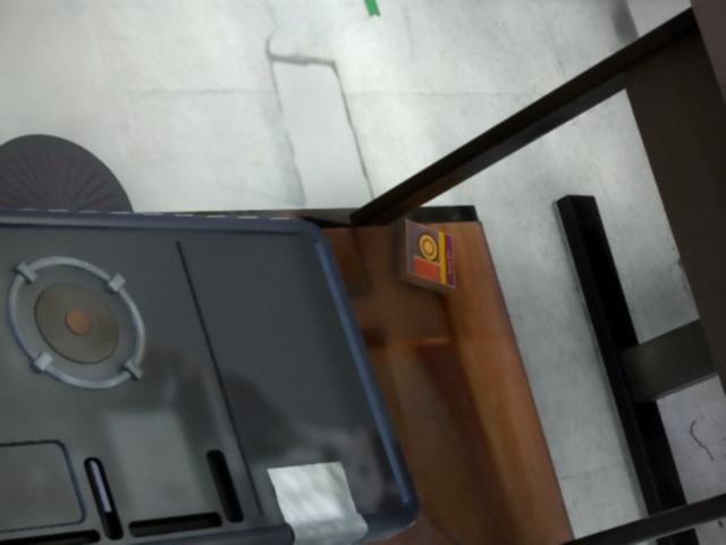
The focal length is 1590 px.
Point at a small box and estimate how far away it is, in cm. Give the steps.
Location: (424, 250)
Opposite edges: (423, 226), (425, 288)
Size in the image = sqrt((425 - 423)^2 + (288 - 226)^2) = 62 px
Physical size ≈ 8.5 cm
Depth = focal length * physical size / size in the image = 1590 * 8.5 / 62 = 218.0 cm
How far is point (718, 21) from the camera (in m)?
1.612
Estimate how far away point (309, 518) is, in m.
1.524
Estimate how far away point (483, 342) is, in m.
2.197
